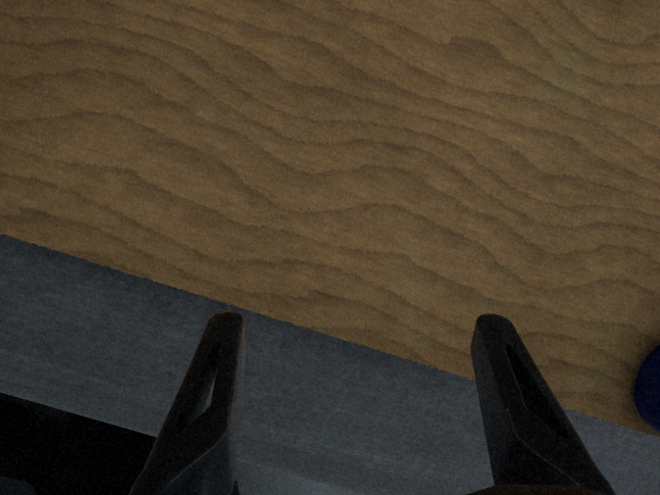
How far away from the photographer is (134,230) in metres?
0.155

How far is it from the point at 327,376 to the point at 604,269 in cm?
8.6

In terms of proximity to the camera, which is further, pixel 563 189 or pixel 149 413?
pixel 149 413

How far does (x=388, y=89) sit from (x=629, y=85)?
0.059 meters

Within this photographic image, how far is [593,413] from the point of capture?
0.617 feet

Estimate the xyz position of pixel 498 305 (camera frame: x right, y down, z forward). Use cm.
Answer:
(4.0, 1.4, 17.7)

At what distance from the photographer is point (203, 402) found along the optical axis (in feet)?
0.375

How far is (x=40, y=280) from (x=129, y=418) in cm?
6.5

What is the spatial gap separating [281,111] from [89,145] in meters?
0.041

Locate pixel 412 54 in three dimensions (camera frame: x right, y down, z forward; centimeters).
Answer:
(1.8, -4.3, 16.2)

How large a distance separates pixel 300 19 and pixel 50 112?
5.5 cm

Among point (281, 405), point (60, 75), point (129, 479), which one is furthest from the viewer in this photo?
point (129, 479)

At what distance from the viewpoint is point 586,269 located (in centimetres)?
18.1

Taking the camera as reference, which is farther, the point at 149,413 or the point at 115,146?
the point at 149,413

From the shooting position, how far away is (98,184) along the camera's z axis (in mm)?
152

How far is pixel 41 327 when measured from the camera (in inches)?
8.14

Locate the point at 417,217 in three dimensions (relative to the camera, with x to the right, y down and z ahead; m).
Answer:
(0.020, -0.007, 0.169)

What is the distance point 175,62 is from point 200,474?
0.089 metres

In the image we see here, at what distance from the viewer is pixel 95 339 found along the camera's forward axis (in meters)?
0.210

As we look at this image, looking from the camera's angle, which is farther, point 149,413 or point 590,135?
point 149,413

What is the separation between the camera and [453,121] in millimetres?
167

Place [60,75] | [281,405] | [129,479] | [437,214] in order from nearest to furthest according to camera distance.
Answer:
[60,75] < [437,214] < [281,405] < [129,479]

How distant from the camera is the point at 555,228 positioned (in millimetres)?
177
